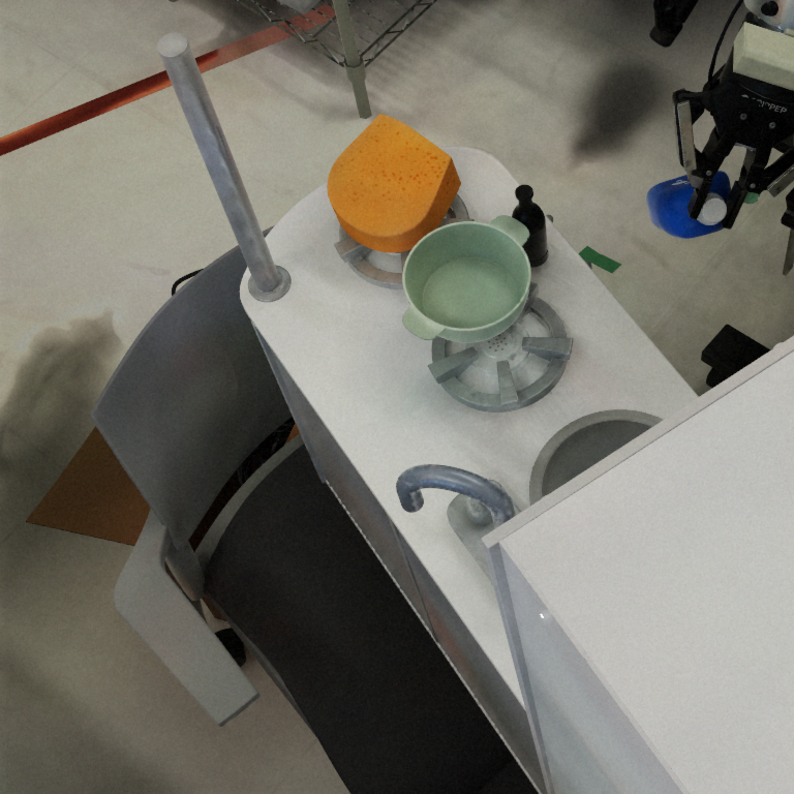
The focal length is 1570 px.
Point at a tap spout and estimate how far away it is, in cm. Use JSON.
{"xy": [411, 482], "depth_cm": 128.4}
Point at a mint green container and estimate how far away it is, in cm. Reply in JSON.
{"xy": [470, 265], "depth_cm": 151.1}
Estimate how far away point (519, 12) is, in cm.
290.5
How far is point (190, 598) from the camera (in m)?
1.914
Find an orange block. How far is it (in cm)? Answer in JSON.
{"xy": [394, 172], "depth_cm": 152.5}
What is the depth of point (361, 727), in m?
1.774
